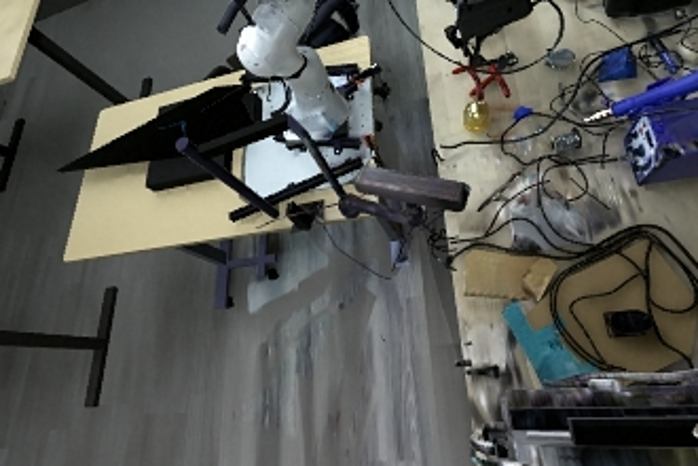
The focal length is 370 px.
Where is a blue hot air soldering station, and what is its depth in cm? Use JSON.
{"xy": [696, 136], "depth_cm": 70.3}
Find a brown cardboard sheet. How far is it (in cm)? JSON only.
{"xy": [614, 274], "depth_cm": 78.2}
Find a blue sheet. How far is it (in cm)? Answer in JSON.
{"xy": [544, 354], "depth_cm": 77.3}
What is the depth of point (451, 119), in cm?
102.3
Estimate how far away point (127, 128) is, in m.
1.522
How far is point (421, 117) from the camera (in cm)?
206.0
